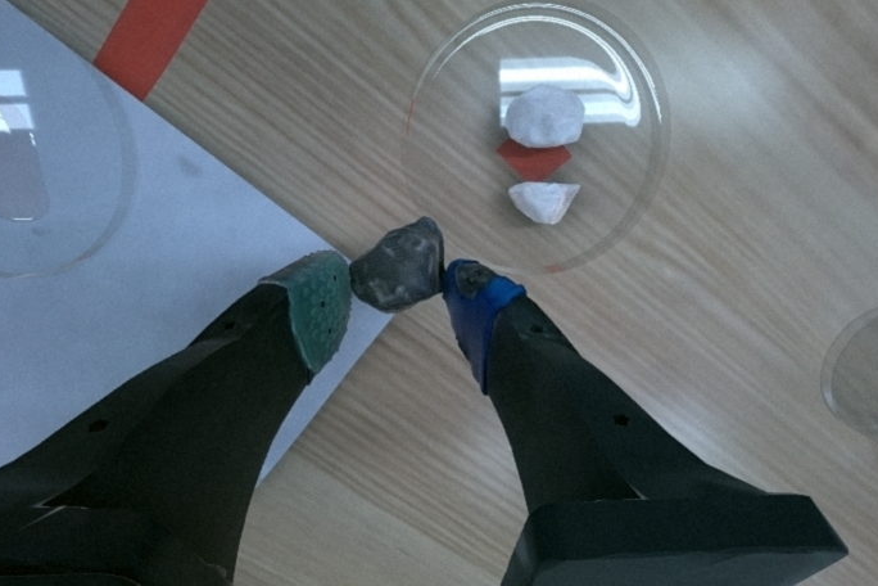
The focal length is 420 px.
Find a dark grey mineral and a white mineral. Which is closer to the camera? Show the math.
Dark grey mineral: pixel (403, 280), depth ≈ 10.8 cm
White mineral: pixel (542, 121), depth ≈ 13.7 cm
Depths: 10.8 < 13.7
Answer: dark grey mineral
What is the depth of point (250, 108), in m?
0.151
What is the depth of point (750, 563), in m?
0.040
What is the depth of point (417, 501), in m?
0.192
